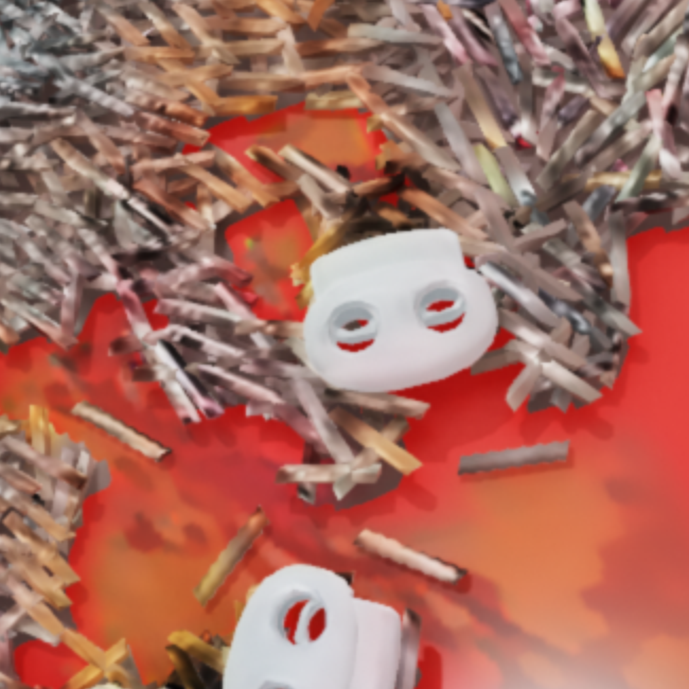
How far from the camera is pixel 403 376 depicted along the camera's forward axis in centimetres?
17.3

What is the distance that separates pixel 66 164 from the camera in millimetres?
191

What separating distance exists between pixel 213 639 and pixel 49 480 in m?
0.03

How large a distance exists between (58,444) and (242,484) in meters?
0.02

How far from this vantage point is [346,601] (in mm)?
167

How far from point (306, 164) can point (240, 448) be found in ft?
0.12

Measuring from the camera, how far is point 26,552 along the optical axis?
0.586 feet

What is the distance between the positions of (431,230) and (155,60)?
0.141 ft

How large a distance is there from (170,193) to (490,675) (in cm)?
6.9

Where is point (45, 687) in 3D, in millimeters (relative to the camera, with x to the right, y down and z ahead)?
(-34, 39, 176)

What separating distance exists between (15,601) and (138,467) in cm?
2.1

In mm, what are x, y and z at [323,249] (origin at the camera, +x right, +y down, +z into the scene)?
(-3, -11, 184)

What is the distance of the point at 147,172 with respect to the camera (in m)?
0.19

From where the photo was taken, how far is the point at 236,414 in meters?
0.18

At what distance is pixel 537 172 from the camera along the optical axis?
0.612 feet

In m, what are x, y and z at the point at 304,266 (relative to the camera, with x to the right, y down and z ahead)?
(-0.005, -0.009, 0.184)

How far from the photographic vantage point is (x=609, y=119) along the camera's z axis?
7.27 inches

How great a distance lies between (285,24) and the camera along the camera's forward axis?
7.61 inches
